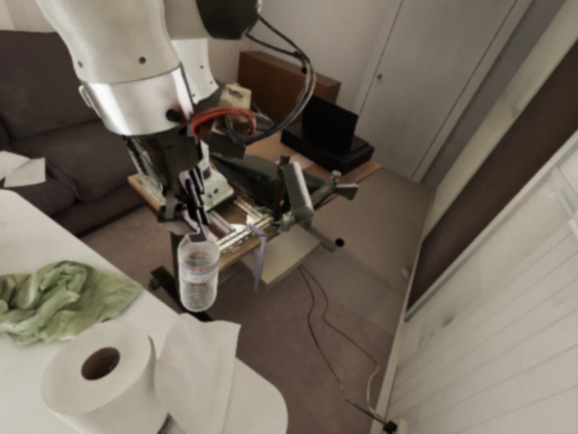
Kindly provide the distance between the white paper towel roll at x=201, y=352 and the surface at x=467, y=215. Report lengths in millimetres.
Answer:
approximately 1658 millimeters
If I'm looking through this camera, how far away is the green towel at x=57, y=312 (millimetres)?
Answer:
approximately 654 millimeters
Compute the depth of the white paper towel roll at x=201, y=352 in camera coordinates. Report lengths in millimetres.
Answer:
approximately 627 millimeters
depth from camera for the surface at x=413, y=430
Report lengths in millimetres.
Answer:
approximately 1017 millimeters
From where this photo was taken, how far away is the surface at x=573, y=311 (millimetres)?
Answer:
approximately 621 millimeters
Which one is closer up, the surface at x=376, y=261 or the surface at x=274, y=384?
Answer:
the surface at x=274, y=384
